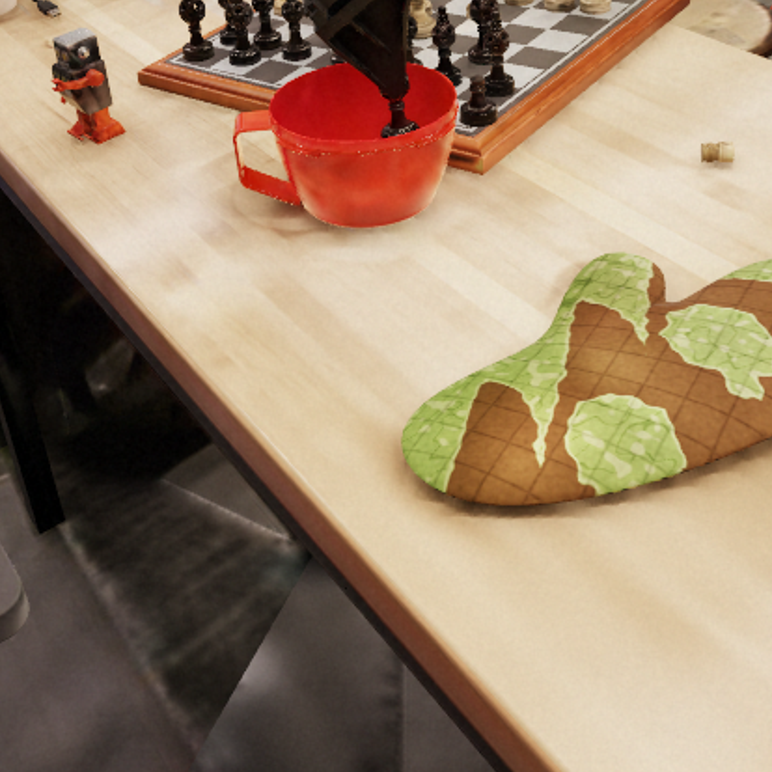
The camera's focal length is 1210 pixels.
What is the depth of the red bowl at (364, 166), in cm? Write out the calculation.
Physical size: about 16.3 cm
Opposite edges: (233, 145), (451, 145)
Size in the image = 451 - 233 = 218 px
Distance = focal length * physical size / size in the image = 1210 * 16.3 / 218 = 90.5 cm
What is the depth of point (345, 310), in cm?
80.4
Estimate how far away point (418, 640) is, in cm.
59.6
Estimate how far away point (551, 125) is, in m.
0.986
